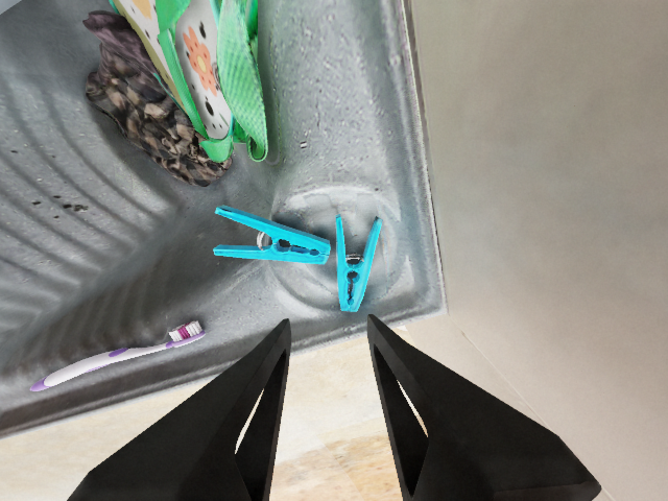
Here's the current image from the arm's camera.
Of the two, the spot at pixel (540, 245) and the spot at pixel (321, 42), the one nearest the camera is the spot at pixel (540, 245).
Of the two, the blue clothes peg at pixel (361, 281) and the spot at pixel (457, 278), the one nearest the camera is the spot at pixel (457, 278).
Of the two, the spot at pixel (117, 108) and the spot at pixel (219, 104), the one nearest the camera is the spot at pixel (219, 104).
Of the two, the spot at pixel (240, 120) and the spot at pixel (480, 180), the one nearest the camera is the spot at pixel (480, 180).
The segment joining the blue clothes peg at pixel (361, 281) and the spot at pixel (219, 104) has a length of 197 millimetres.
